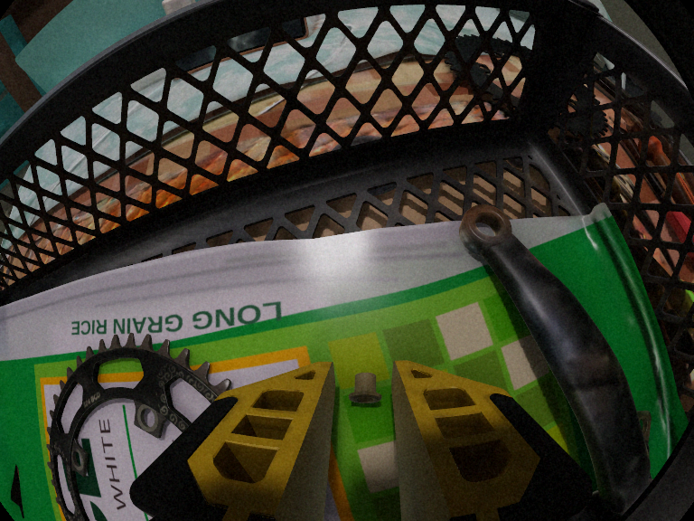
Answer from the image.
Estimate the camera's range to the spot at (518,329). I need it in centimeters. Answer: 10.6 cm
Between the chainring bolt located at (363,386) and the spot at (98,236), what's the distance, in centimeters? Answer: 16.3 cm
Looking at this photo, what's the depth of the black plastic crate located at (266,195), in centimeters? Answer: 14.6 cm
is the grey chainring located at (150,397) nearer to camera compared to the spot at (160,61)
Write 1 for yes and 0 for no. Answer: 0
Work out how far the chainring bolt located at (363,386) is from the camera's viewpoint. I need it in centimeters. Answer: 9.5 cm
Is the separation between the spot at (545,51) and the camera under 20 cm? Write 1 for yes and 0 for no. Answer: 1
